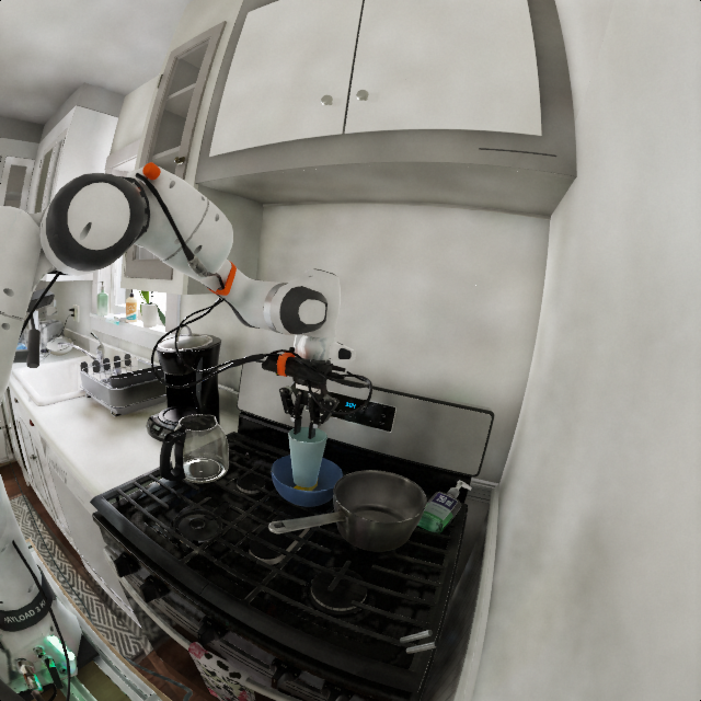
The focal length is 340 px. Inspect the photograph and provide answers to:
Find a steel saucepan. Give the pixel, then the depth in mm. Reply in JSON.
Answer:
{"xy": [391, 516], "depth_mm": 714}

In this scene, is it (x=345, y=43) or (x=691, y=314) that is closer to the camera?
(x=691, y=314)

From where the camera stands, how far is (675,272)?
15.5 centimetres

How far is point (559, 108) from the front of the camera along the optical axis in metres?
0.43

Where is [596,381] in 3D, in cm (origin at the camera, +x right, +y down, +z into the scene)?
(26.9, 3.4, 30.5)

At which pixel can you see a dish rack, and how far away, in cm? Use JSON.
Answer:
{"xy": [124, 403], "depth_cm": 103.1}

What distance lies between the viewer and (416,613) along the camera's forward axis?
1.567ft

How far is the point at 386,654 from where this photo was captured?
0.39 m

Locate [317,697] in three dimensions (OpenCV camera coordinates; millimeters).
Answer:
(-59, 615, 378)

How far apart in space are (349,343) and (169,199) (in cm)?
72.5

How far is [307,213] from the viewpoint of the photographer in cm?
101.9

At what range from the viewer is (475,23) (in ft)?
1.46

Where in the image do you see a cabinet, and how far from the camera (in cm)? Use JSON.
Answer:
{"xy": [168, 156], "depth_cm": 82.9}

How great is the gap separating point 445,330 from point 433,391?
0.578 ft

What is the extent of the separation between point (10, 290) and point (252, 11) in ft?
3.51

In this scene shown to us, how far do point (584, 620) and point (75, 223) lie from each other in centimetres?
53.6

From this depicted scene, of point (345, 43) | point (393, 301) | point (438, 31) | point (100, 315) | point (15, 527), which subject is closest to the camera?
point (15, 527)

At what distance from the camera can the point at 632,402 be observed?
0.676 feet

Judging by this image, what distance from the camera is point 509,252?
80.1 centimetres

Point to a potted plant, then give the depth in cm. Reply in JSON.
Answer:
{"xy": [152, 311], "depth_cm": 140.2}

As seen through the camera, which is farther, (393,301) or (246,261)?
(246,261)
